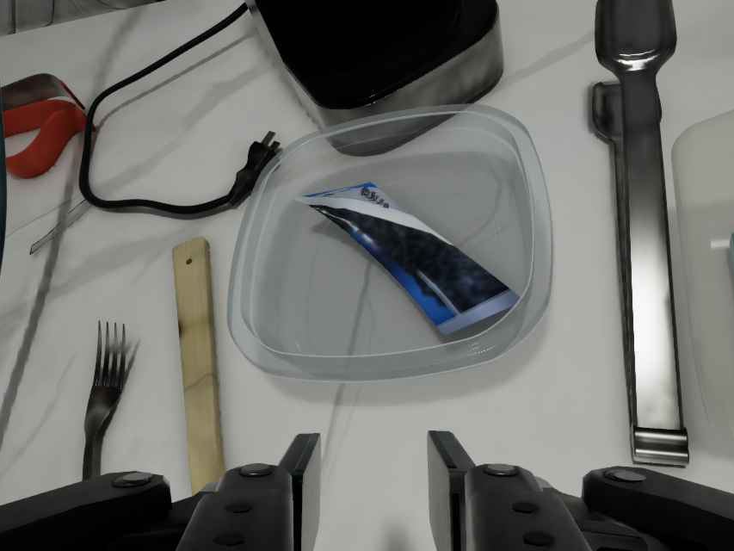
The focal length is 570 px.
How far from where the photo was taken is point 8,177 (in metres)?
0.524

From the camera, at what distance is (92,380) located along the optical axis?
361 millimetres

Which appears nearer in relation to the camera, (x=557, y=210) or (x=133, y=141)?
(x=557, y=210)

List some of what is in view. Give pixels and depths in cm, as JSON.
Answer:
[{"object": "black power cord", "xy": [238, 189], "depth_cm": 40.5}, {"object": "wooden spatula", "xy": [206, 453], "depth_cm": 30.0}, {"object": "silver utensil", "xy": [657, 404], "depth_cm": 24.3}, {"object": "snack bar", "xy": [451, 270], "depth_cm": 30.7}, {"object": "steel fork", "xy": [101, 396], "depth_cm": 34.8}]

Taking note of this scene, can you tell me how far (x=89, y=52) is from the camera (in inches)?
24.24

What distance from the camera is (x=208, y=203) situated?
1.330 ft

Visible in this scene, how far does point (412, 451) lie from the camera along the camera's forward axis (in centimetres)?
27.8

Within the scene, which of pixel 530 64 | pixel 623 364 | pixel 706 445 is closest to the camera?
pixel 706 445

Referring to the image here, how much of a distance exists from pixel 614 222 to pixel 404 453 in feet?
0.558

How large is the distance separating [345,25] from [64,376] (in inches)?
12.06

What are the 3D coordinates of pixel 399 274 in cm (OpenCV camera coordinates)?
(1.8, -0.1, 32.1)

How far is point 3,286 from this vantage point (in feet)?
1.441

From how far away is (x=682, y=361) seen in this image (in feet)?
0.868

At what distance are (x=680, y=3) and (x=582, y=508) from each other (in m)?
0.421

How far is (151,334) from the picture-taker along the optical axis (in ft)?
1.209

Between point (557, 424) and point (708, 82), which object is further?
point (708, 82)

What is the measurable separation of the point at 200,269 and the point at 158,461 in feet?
0.401

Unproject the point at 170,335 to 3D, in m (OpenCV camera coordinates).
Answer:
(-0.124, 0.038, 0.363)
